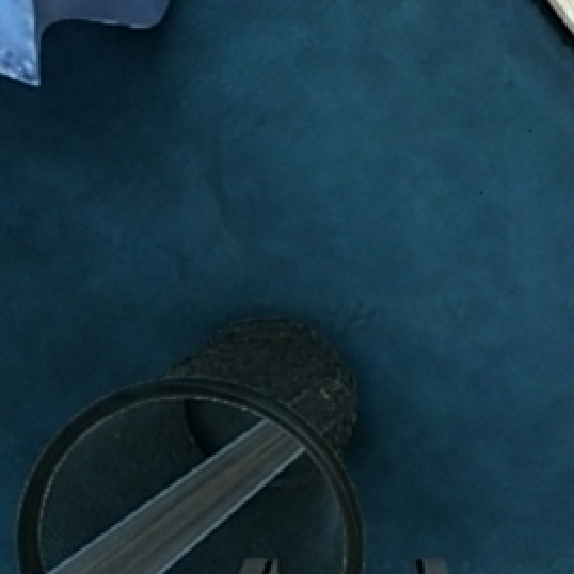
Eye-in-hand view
How much distance separates the camera from the spot at pixel (272, 190)? Answer in millimeters. -> 207 mm.
How far from the camera would you say the spot at pixel (167, 139) is? Answer in millimeters. -> 213 mm.
Tell me the depth offset from the spot at pixel (359, 156) to the spot at pixel (188, 348). Answer in millimeters. -> 34 mm.
Depth of the spot at pixel (150, 22) from the viewer? Answer in millimeters. -> 186 mm.
I'd like the distance from the camera to the spot at pixel (481, 549). Answer in millimeters. -> 216 mm.
Any idea how far the spot at pixel (272, 190) is from the spot at pixel (150, 22)? Answer in millimeters. -> 83 mm.
What distance separates the spot at pixel (481, 549) from the spot at pixel (359, 156)? Answer in millimeters. -> 198 mm.
For this image, determine the depth of the spot at pixel (487, 404). Answer in millimeters. -> 203 mm.
